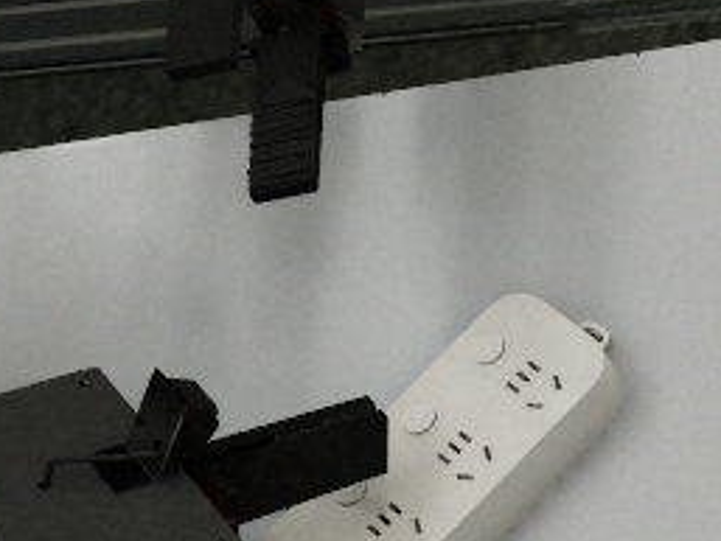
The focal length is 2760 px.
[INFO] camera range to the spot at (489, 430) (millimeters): 1146
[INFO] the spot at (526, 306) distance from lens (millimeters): 1174
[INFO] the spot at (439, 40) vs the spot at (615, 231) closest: spot at (615, 231)
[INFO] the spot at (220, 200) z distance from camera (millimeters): 1313
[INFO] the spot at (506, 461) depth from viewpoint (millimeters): 1135
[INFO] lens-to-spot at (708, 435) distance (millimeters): 1142
